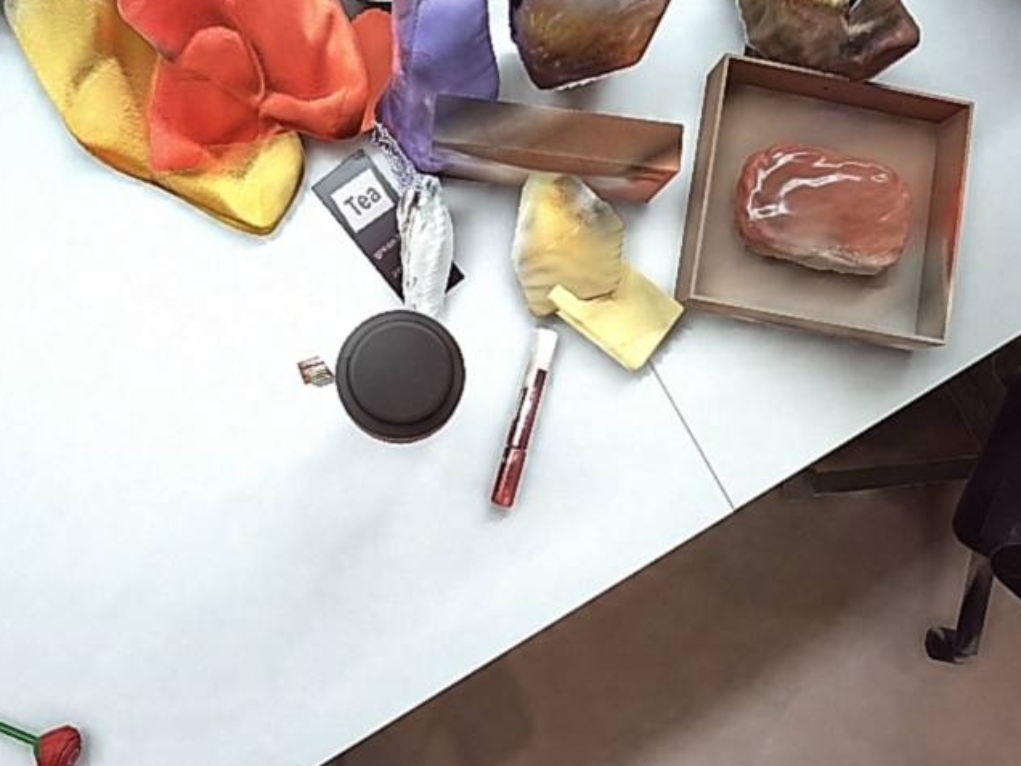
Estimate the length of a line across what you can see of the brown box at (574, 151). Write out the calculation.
Actual size ≈ 17.5 cm
Edges: (432, 134), (680, 165)
Size in the image = √((680 - 432)² + (165 - 134)²) = 250 px
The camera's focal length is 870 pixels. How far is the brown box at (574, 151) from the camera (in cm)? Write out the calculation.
Distance from the camera = focal length · actual size / size in the image = 870 · 17.5 / 250 = 60.9 cm
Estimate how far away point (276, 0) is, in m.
0.604
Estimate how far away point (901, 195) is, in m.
0.671
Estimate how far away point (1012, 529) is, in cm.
96.6
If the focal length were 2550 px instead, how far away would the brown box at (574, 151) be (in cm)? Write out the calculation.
Distance from the camera = focal length · actual size / size in the image = 2550 · 17.5 / 250 = 178.5 cm
